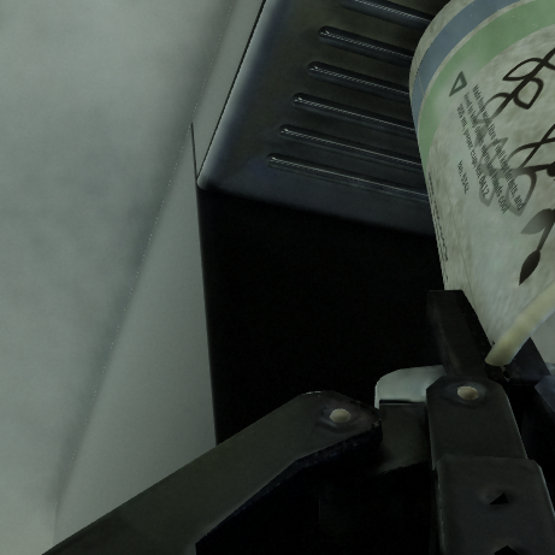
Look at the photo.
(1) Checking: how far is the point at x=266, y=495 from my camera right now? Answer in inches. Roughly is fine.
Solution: approx. 4 inches
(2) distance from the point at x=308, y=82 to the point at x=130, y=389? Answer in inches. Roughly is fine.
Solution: approx. 5 inches
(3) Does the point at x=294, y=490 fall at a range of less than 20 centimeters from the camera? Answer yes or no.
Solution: yes
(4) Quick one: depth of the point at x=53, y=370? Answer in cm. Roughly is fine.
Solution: approx. 37 centimeters
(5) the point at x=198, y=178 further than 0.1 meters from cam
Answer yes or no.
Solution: yes
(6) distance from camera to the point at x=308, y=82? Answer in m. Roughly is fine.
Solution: approx. 0.24 meters
